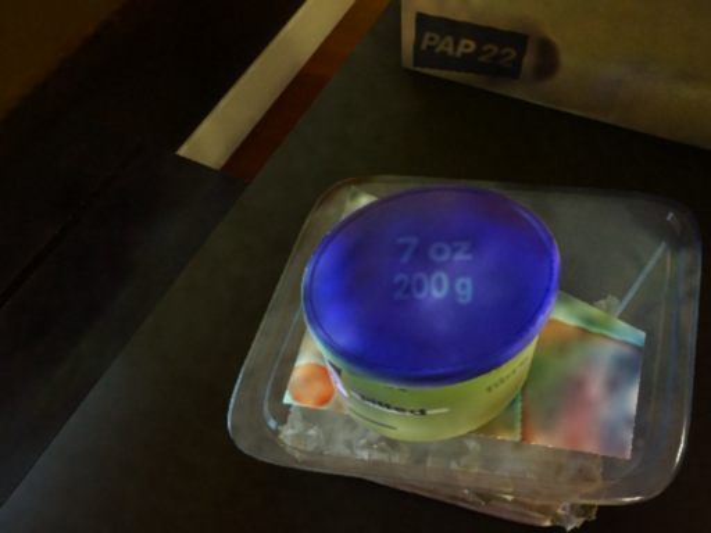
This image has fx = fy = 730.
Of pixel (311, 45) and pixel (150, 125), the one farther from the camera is pixel (311, 45).
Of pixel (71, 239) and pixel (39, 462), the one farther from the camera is pixel (71, 239).
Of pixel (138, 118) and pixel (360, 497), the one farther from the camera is pixel (138, 118).
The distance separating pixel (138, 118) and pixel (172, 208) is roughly 42.7 centimeters.
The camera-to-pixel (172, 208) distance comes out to 85.0 centimeters.
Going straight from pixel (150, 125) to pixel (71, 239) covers 45.9 centimeters.
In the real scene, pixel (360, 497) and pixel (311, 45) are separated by 141.6 centimeters, point to point.
